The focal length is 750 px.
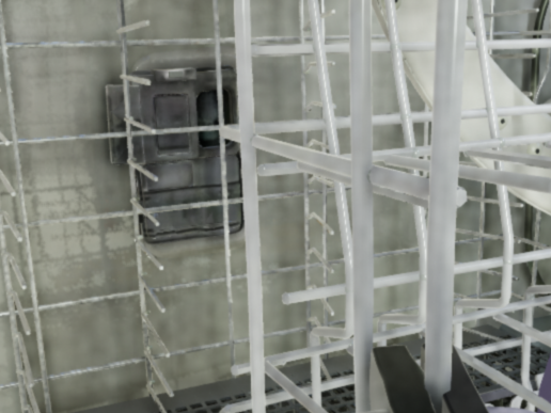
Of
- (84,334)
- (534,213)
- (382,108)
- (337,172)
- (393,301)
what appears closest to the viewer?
(337,172)

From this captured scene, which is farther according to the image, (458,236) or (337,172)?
(458,236)

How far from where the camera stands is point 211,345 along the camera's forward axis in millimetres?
625

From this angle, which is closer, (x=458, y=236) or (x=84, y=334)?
(x=84, y=334)

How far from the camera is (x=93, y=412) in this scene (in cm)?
58.4

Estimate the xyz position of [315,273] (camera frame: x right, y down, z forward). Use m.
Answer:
(0.040, 0.067, 0.740)

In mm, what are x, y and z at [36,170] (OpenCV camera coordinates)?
(-191, -29, 607)

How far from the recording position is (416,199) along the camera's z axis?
198 millimetres

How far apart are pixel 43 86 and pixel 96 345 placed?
8.82 inches

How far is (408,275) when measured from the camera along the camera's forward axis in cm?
28.6

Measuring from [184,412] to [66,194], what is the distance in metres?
0.202

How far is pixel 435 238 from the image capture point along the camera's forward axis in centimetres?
13.3

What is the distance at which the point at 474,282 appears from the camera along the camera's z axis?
818 millimetres

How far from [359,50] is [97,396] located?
1.896 ft

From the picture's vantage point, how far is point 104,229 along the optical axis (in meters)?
0.638

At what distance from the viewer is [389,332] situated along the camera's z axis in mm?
321

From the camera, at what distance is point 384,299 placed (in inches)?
30.61

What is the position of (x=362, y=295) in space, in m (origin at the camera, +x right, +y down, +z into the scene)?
(0.019, 0.020, 0.164)

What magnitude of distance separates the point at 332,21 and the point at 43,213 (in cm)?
30.8

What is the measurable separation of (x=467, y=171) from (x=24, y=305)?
1.577 feet

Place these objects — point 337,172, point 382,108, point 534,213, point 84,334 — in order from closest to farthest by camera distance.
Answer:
1. point 337,172
2. point 84,334
3. point 382,108
4. point 534,213

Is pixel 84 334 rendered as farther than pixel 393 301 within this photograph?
No

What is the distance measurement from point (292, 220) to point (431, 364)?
1.902 feet
